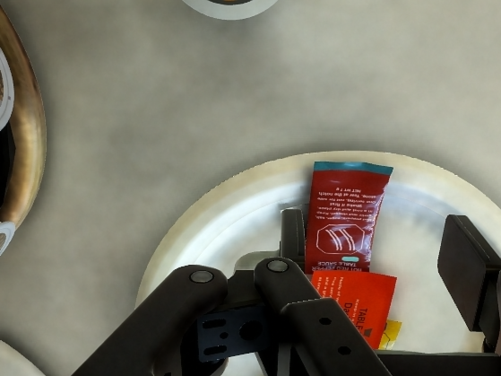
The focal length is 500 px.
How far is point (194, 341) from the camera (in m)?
0.119
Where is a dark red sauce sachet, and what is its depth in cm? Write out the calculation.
Position in the image: (337, 188)
Edges: (308, 215), (376, 223)
Span in pixels = sqrt((376 - 308)^2 + (223 - 215)^2) = 68 px
Physical span ≈ 3.4 cm
Depth = focal length * physical span / span in pixels = 500 * 3.4 / 68 = 25.0 cm
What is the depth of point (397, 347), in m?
0.300
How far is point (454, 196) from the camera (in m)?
0.237
